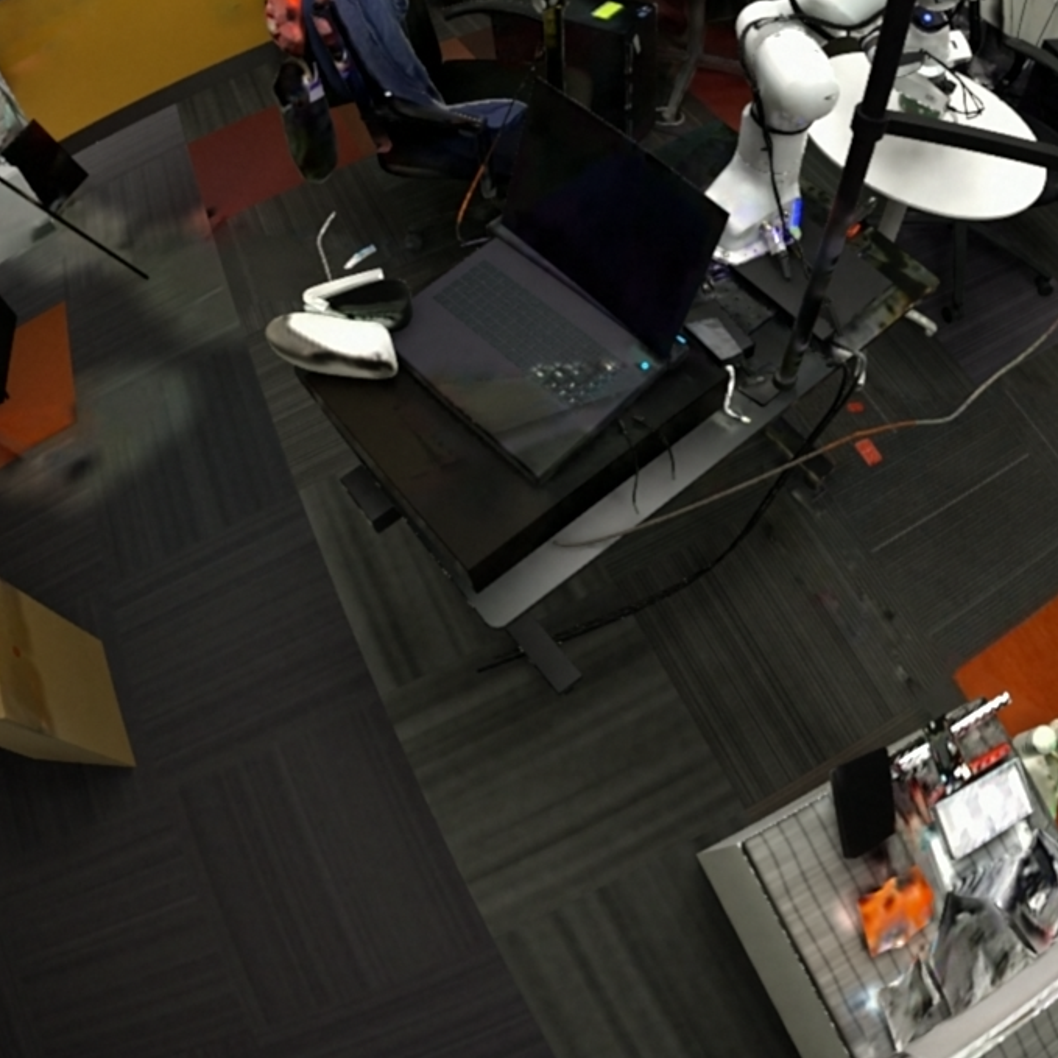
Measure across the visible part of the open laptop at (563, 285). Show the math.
Physical size ~ 45.1 cm
Edge pixels: (470, 426), (652, 154)
Size in pixels = sqrt((652 - 470)**2 + (426 - 154)**2) = 327 px
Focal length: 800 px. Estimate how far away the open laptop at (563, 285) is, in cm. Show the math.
Depth = focal length * physical size / size in pixels = 800 * 45.1 / 327 = 110.3 cm
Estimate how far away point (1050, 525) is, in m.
1.853
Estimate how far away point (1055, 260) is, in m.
2.274
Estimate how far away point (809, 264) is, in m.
1.269
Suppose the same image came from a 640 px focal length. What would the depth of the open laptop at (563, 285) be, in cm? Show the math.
Depth = focal length * physical size / size in pixels = 640 * 45.1 / 327 = 88.3 cm
